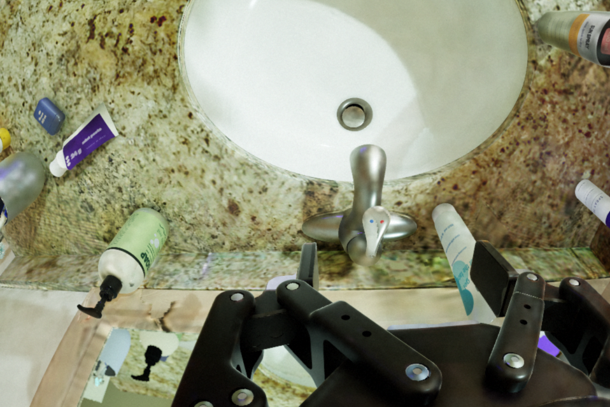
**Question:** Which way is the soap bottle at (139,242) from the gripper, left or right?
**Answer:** Left.

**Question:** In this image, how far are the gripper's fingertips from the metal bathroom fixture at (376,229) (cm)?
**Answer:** About 15.4 centimetres.

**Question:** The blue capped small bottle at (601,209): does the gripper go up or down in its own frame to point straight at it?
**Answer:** Down.

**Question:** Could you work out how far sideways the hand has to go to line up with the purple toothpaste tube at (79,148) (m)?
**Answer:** Left 0.379 metres.

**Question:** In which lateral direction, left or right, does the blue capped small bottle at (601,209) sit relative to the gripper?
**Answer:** Right.

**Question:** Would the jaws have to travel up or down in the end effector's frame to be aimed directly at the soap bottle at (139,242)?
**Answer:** Down.

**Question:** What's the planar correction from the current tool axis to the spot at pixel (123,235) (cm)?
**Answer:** Left 30.4 centimetres / down 7.4 centimetres.

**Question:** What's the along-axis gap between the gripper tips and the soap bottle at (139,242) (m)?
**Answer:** About 0.202 metres.

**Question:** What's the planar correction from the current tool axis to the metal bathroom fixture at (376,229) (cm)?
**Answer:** Right 1.2 centimetres / down 4.7 centimetres.

